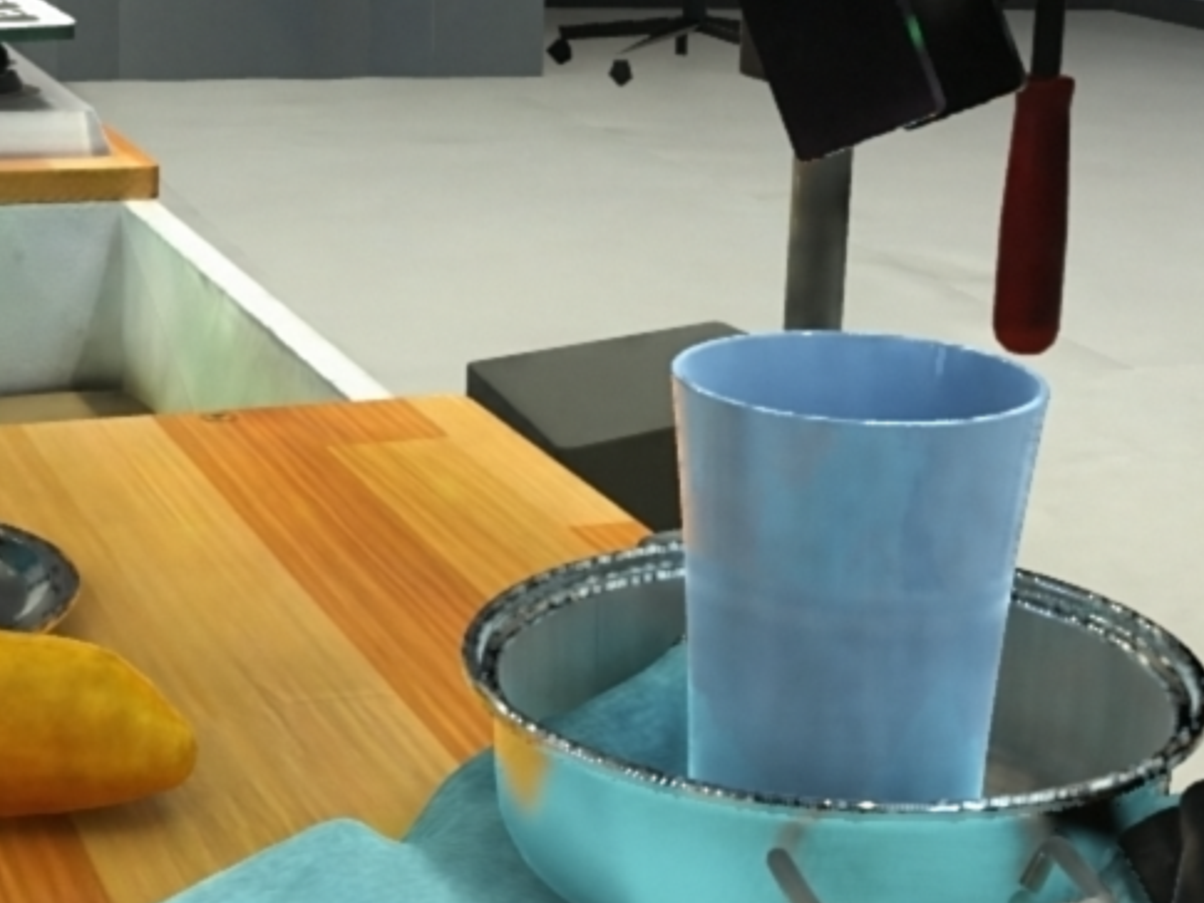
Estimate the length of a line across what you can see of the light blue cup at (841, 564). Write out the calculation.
Real size ≈ 4.2 cm
Edges: (685, 555), (1012, 575)
Apparent size = sqrt((1012 - 685)^2 + (575 - 555)^2) = 328 px
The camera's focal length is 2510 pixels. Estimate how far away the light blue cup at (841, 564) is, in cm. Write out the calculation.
Depth = focal length * real size / apparent size = 2510 * 4.2 / 328 = 32.1 cm
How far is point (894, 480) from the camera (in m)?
0.307
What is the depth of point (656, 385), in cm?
201.7
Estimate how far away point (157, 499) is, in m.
0.513
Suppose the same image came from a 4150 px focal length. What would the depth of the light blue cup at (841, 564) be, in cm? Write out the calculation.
Depth = focal length * real size / apparent size = 4150 * 4.2 / 328 = 53.1 cm
